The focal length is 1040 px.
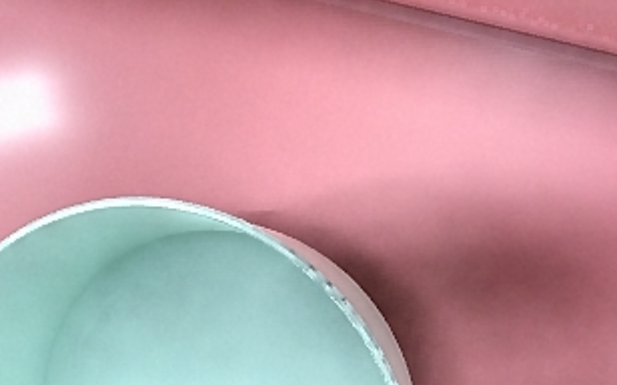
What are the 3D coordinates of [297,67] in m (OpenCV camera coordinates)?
(-0.003, -0.031, 0.262)

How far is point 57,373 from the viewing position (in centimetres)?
28.1

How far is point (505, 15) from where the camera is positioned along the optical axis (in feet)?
0.714

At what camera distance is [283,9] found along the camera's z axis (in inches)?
10.31

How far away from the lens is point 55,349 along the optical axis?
27.8cm

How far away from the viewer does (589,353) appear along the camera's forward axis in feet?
0.801

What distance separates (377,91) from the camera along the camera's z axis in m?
0.256

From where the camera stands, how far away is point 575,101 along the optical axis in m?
0.240

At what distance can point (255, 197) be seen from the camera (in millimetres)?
269

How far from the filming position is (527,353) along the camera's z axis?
24.9cm

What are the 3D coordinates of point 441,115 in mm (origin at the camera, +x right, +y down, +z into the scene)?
(32, -19, 251)
